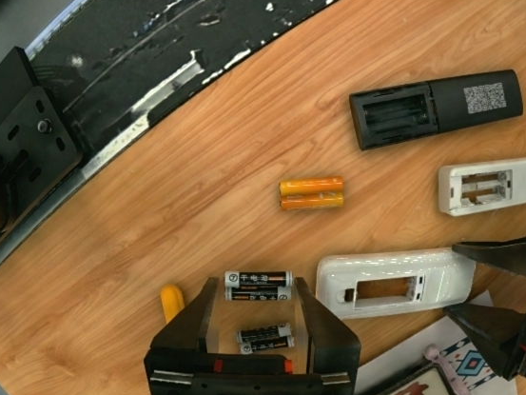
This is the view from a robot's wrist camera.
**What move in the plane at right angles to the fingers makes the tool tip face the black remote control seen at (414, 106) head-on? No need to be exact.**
11 cm to the right / 13 cm up

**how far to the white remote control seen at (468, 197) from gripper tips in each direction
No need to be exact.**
16 cm to the right / 6 cm up / 2 cm forward

